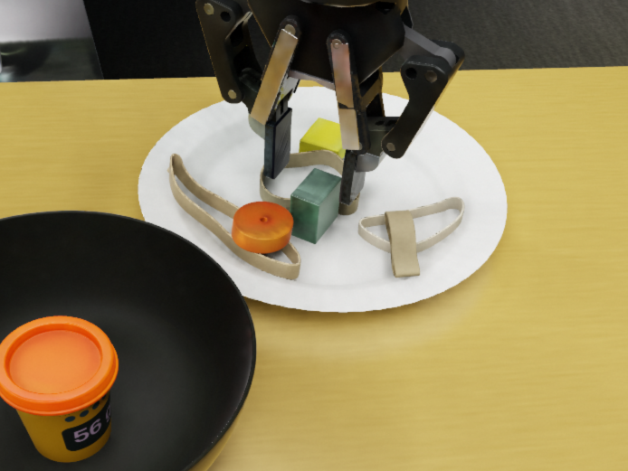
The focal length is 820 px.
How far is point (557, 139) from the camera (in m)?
0.590
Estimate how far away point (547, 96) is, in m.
0.629
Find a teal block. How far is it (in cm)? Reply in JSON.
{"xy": [313, 221], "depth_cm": 48.1}
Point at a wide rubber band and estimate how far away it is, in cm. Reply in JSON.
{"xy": [395, 230], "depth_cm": 48.4}
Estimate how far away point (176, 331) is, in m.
0.413
